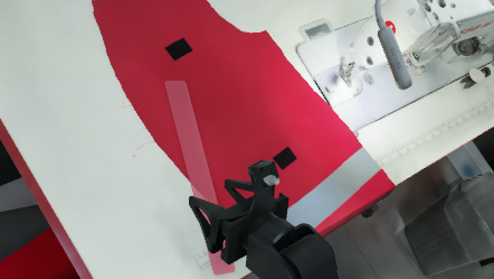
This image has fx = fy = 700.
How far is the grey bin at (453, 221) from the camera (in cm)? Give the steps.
True size ≈ 21.5 cm
Edges: (442, 196), (479, 260)
Size in pixels = √((479 − 442)² + (260 − 196)²) = 74 px
Distance = focal length × true size ÷ size in pixels = 700 × 21.5 ÷ 74 = 203.4 cm
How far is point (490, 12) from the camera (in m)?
1.145
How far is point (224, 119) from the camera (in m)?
1.089
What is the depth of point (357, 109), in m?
1.231
